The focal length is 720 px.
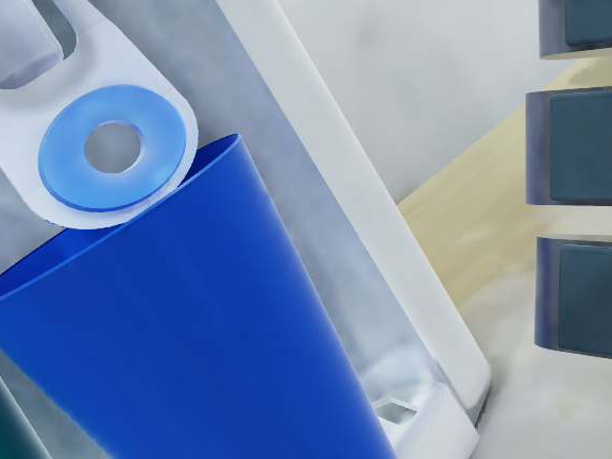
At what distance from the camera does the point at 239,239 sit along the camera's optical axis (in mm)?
164

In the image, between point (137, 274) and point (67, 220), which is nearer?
point (137, 274)

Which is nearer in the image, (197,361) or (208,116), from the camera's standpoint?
(197,361)

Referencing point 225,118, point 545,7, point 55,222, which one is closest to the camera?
point 545,7

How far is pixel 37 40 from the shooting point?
0.19 m

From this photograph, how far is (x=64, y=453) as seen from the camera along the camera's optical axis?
0.24 metres

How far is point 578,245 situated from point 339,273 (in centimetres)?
11.4

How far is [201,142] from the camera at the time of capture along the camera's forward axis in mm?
247

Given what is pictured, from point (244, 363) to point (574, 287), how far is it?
2.90 inches

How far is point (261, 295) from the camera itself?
0.17 meters

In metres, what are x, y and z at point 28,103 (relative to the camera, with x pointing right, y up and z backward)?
(-0.069, 0.031, -0.183)

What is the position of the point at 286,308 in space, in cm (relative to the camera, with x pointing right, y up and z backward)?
(-0.5, -1.9, -17.3)

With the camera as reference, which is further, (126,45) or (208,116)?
(208,116)

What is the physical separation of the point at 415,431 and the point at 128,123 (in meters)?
0.13

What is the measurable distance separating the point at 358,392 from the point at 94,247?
0.08 m

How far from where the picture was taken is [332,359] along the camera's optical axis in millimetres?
184

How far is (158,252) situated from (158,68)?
10.4cm

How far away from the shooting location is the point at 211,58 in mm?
230

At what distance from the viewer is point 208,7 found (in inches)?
8.62

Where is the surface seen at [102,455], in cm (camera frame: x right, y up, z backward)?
(-6.8, -7.6, -24.6)

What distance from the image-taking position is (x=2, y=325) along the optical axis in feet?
0.52

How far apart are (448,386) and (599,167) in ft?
0.41

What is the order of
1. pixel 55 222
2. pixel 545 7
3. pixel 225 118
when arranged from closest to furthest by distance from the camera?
pixel 545 7 → pixel 55 222 → pixel 225 118
